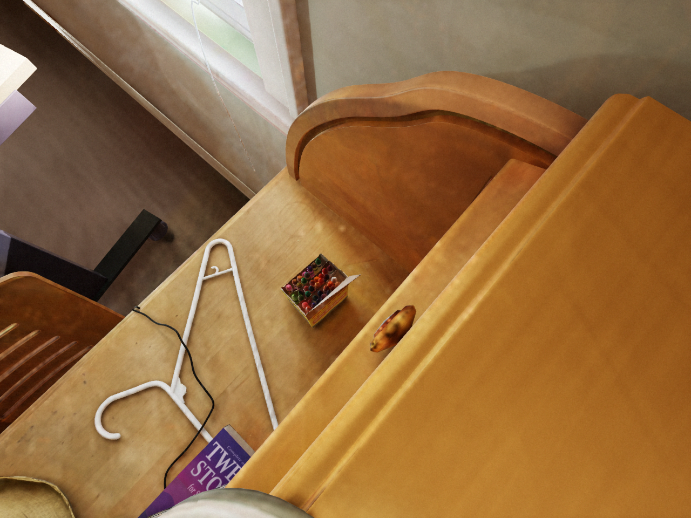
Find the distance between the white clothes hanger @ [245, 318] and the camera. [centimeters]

about 58.9 centimeters

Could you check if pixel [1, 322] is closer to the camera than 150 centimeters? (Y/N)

Y

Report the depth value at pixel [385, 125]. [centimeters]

about 35.8 centimeters

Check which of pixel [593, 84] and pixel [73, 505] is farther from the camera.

pixel [73, 505]

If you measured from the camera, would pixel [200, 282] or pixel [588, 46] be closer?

pixel [588, 46]

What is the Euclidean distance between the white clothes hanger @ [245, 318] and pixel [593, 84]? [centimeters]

about 49.7 centimeters

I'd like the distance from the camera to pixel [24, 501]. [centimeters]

about 50.9 centimeters

